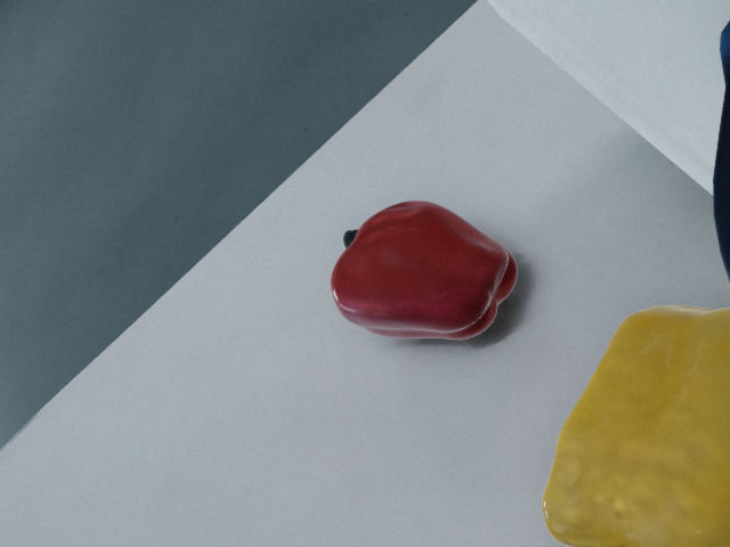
What's the distance to the red bell pepper at (x=405, y=279) from the camera position, in mm? Leave out the unit.
314
What's the distance to point (x=556, y=186) from the camera position, in mm? Leave out the unit.
357
What's the distance to point (x=524, y=123) from the camera position, in mm? Leave out the unit.
384
What's the distance to point (x=391, y=343) from the camera position, in mm? Leave out the unit.
381
What's the distance to point (x=594, y=452) from the camera position, in mm? Leave out the unit.
233
What's the distance to point (x=658, y=287) from the camera position, in mm? Leave out the unit.
307
